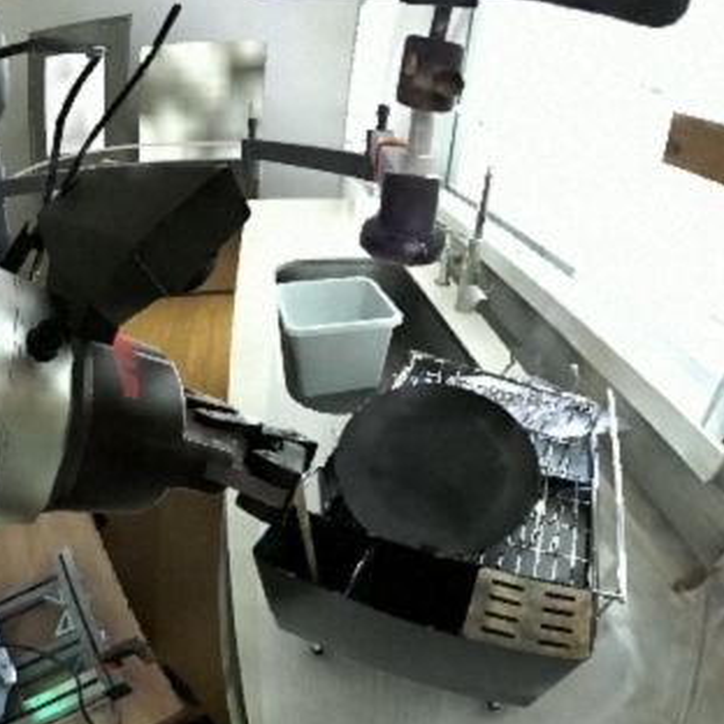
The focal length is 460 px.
In three-dimensional space, how far apart are the spot at column 293, row 523 and the spot at column 688, row 411 in cm? A rough figure will do. Just the number. 57
Depth of the dish pan located at column 330, row 353 from the viewer in cm? A rough figure will do. Just the number. 110
Is the spot at column 560, row 648 nearer than 60 cm to the camera or not? Yep.
